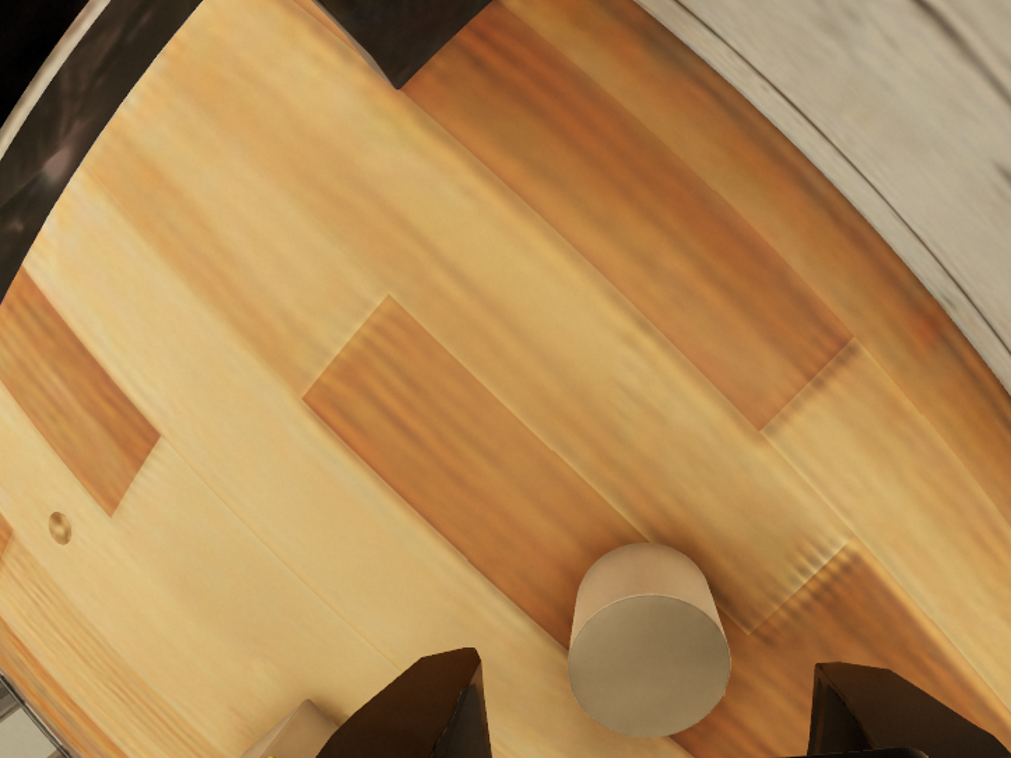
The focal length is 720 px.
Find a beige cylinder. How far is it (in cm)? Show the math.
Location: (662, 644)
Edges: (570, 640), (726, 640)
Size in pixels = 726 - 570 = 156 px
Actual size ≈ 2.7 cm
Distance from the camera = focal length × actual size / size in pixels = 720 × 2.7 / 156 = 12.5 cm
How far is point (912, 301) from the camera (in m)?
0.134
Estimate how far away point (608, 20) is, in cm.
12.3
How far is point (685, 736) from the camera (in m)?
0.156
